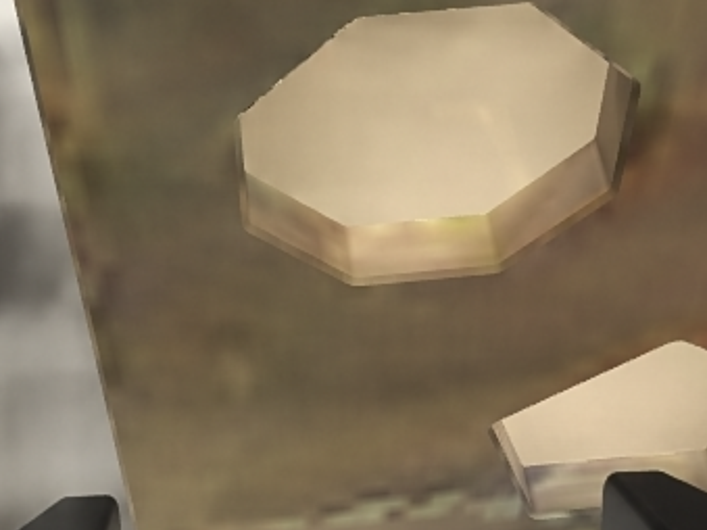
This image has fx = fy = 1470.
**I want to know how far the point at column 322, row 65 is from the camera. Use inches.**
About 11.6 inches from the camera.

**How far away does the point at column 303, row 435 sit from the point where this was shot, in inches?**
The depth is 7.4 inches.

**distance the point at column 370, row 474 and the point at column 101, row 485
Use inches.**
It's about 2.4 inches.

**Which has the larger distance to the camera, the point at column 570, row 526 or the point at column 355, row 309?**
It's the point at column 570, row 526.

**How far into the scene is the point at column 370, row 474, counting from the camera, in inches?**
Its depth is about 7.8 inches.

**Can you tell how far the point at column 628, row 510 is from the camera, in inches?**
Maybe 4.1 inches.

